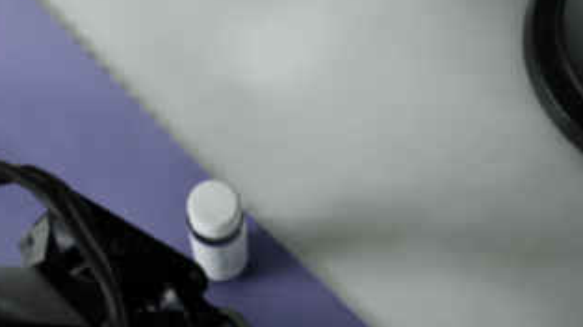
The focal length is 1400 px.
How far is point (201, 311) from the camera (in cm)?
46.1
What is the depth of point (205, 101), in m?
0.67
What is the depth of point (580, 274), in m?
0.62
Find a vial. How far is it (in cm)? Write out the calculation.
Position in the image: (218, 268)
Edge pixels: (193, 248), (246, 244)
Span in the image = √((246 − 193)² + (248 − 244)²) = 53 px
True span ≈ 2.3 cm
Depth = focal length × true span ÷ span in the image = 1400 × 2.3 ÷ 53 = 60.8 cm
